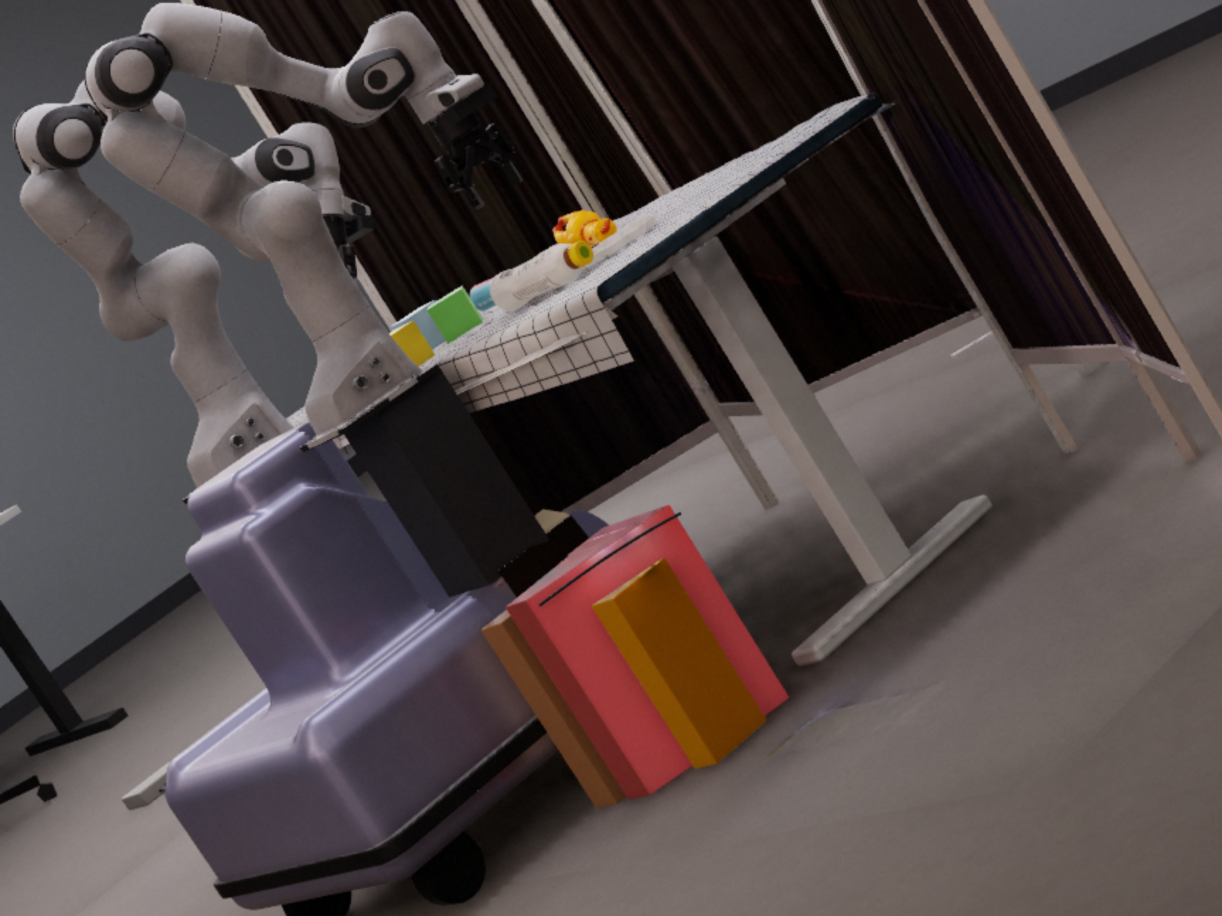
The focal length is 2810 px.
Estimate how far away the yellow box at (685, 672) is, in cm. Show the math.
Actual span ≈ 31.4 cm
Edge pixels: (627, 581), (734, 748)
Span in pixels = √((734 − 627)² + (748 − 581)²) = 198 px
Distance from the camera = focal length × actual span / span in pixels = 2810 × 31.4 / 198 = 445.6 cm
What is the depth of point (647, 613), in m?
4.36
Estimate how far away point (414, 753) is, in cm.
442.7
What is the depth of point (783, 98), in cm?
531.0
